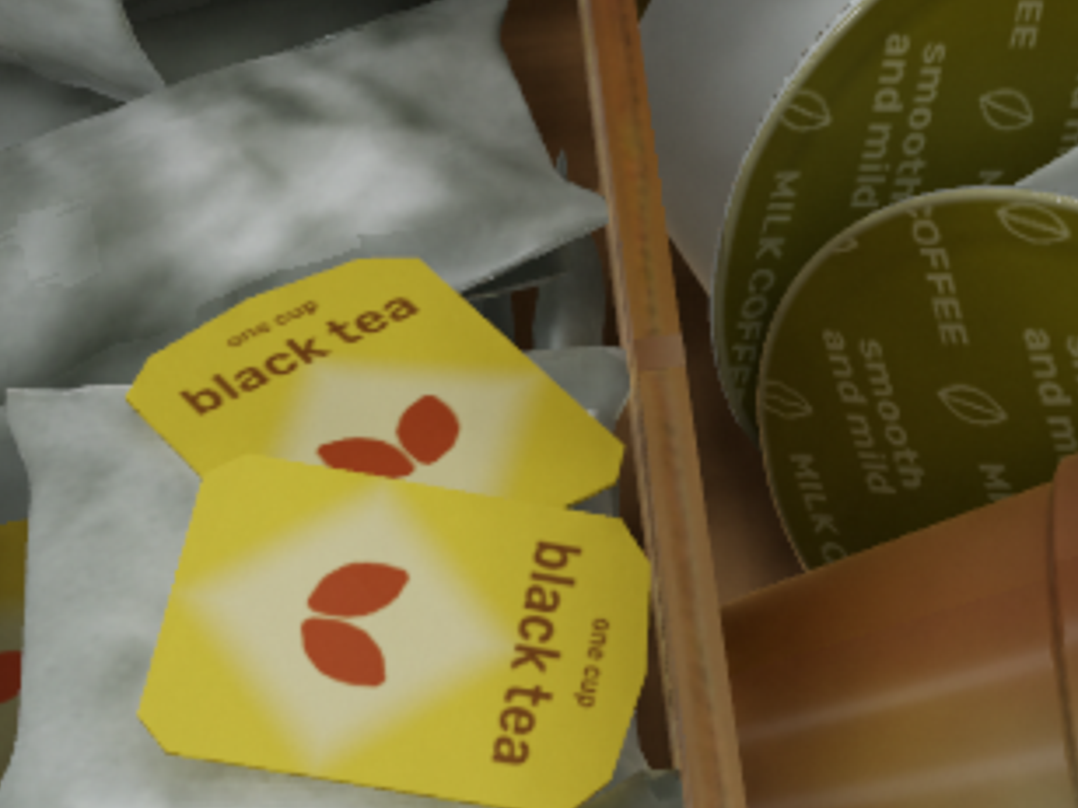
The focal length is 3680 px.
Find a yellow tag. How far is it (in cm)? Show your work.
Location: (302, 582)
Edge pixels: (168, 597), (643, 680)
Size in the image = √((643 - 168)² + (680 - 597)²) = 482 px
Actual size ≈ 3.2 cm
Depth = focal length · actual size / size in the image = 3680 · 3.2 / 482 = 24.4 cm
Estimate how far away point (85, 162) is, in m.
0.30
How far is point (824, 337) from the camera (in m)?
0.28
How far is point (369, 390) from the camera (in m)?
0.26
